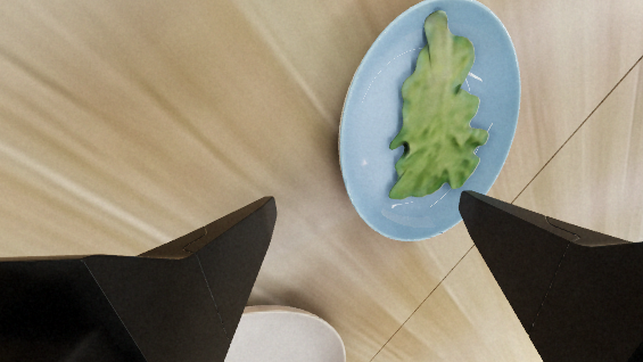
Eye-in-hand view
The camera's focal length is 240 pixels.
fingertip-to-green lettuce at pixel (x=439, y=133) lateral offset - 7.4 centimeters to the right
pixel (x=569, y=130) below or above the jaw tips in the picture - above
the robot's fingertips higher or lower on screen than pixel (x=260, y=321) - higher
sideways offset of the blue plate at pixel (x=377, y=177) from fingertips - 1.7 centimeters to the right
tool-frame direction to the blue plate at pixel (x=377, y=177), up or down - down
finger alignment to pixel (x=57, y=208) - 16.8 centimeters to the left, then 1.1 centimeters down
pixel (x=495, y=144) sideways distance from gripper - 14.6 centimeters to the right
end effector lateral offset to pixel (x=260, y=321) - 8.7 centimeters to the left
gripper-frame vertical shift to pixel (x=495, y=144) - 1.1 centimeters down
